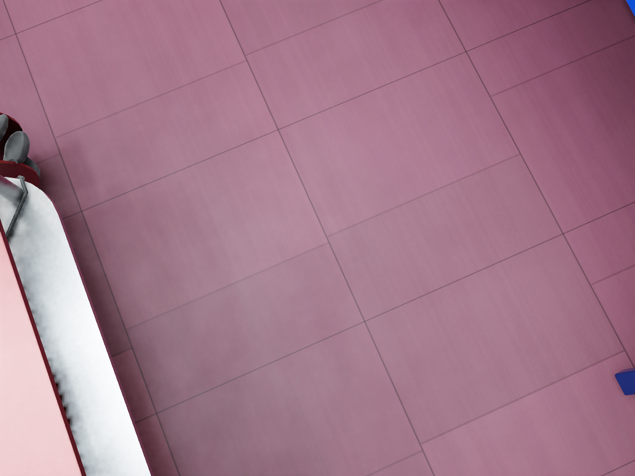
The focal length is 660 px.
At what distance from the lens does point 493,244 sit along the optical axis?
2.992ft

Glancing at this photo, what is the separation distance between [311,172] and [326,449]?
1.232 ft

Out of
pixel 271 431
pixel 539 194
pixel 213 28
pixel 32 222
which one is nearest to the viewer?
pixel 32 222

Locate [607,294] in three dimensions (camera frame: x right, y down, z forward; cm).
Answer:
(39.1, 7.6, 89.5)

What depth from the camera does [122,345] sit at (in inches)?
35.06

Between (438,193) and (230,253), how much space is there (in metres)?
0.301

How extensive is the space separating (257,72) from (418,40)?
9.58 inches

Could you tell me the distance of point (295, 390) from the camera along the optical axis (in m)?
0.874

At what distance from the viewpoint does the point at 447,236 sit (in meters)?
0.915

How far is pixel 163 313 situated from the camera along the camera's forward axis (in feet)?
2.949

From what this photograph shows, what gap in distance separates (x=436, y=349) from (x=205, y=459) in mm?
334

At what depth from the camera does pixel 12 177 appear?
0.831 meters

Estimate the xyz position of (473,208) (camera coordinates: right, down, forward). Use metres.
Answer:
(0.217, -0.041, 0.923)

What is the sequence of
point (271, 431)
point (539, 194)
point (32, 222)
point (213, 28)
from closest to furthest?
point (32, 222) → point (271, 431) → point (539, 194) → point (213, 28)

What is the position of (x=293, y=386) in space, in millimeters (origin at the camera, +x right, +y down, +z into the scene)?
(-32, 197, 875)

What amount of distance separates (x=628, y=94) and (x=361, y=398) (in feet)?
1.900

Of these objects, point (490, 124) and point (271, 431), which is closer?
point (271, 431)

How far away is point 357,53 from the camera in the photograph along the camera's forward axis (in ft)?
3.203

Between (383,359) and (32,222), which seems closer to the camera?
(32,222)

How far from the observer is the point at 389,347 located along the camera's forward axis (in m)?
0.884

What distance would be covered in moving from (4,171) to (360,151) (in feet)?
1.527

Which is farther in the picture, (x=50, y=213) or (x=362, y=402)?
(x=362, y=402)

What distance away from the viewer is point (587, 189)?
0.926 meters
